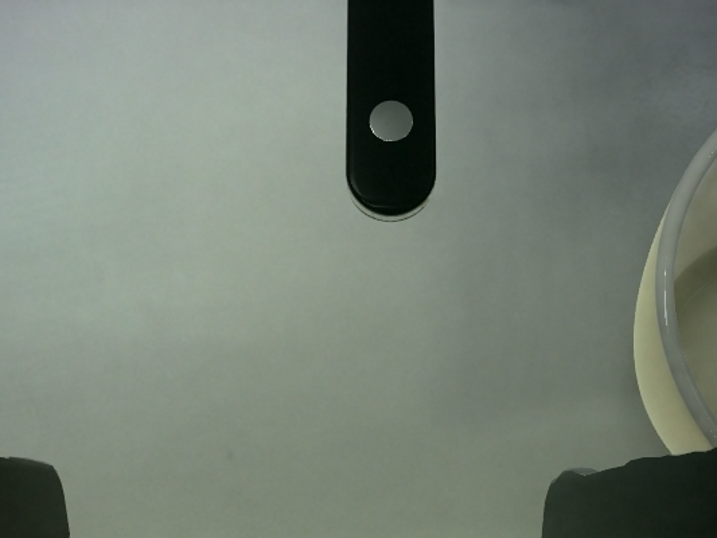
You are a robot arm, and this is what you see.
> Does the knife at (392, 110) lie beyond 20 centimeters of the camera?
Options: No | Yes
No
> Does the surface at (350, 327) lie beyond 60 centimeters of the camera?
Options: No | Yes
No
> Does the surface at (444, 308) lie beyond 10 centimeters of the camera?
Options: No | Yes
Yes
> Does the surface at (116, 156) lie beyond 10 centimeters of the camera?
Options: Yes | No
Yes
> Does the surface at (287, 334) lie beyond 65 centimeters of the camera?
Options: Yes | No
No
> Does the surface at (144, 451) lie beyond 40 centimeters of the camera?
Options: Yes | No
No
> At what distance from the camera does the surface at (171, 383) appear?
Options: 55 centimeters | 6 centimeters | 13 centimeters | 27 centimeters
27 centimeters
